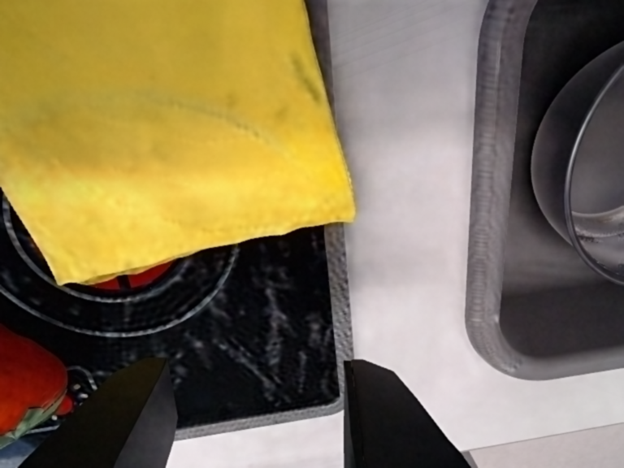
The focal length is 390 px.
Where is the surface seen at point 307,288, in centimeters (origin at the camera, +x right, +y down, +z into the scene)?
(-0.2, 2.1, 14.9)

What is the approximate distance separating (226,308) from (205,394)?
4.2 centimetres

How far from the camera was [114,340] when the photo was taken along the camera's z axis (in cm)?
14.8

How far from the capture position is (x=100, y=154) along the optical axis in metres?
0.118

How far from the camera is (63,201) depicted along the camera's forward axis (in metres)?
0.122

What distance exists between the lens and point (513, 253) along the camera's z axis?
0.221 m

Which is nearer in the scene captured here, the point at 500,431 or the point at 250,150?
the point at 250,150

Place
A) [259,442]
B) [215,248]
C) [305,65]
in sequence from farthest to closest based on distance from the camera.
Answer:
[259,442] → [215,248] → [305,65]

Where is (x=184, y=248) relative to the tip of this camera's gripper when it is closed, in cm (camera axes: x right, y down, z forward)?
(-3.1, -3.0, 4.1)

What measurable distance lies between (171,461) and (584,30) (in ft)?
0.907

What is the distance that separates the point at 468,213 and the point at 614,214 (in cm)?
12.8

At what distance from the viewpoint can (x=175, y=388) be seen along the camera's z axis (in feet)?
0.521

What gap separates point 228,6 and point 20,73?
0.061 metres

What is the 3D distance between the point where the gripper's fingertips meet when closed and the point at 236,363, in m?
0.072

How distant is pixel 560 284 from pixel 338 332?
0.472 ft

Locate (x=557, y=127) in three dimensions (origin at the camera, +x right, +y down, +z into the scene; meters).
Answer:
(0.106, -0.046, 0.167)

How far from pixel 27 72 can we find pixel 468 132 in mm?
138

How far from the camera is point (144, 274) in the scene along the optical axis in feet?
0.458

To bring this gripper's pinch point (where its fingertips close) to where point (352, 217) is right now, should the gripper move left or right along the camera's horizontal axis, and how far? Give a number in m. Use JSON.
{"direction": "right", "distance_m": 0.025}

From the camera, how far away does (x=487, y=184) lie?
0.138 m

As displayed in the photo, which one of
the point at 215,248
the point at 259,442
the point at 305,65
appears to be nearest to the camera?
the point at 305,65

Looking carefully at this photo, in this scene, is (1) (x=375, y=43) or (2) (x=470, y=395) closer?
(1) (x=375, y=43)

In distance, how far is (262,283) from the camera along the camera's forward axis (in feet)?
0.479

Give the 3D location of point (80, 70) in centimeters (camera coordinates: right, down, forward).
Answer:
(-6.5, -4.6, 10.9)

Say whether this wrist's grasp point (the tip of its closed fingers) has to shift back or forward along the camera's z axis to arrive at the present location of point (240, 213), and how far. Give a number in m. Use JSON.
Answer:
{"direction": "forward", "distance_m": 0.039}

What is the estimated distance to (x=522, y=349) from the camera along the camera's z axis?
176 millimetres

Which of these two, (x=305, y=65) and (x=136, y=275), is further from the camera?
(x=136, y=275)
